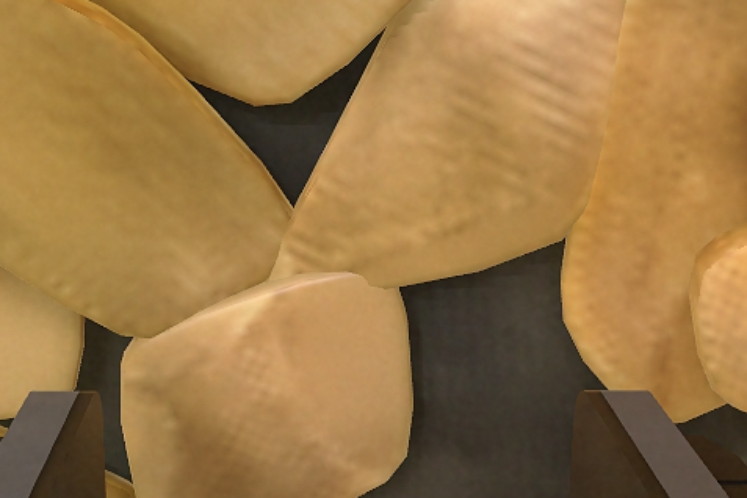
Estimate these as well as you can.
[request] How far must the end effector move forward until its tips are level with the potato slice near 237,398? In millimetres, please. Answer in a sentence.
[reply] The remaining forward travel before the fingers are even with the potato slice near 237,398 is 31 mm.
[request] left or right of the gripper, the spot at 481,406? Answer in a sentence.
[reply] In this image, the spot at 481,406 sits on the gripper's right.
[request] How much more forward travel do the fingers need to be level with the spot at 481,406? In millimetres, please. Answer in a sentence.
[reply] The along-axis distance from the fingertips to the spot at 481,406 works out to 37 mm.
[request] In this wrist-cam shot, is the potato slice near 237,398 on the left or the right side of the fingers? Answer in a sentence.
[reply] The lateral correction needed for the potato slice near 237,398 is to the left.
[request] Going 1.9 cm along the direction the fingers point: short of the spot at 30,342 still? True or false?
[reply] true
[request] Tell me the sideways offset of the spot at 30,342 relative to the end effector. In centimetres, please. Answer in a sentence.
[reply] With respect to the gripper tips, the lateral displacement of the spot at 30,342 is 3.8 cm to the left.
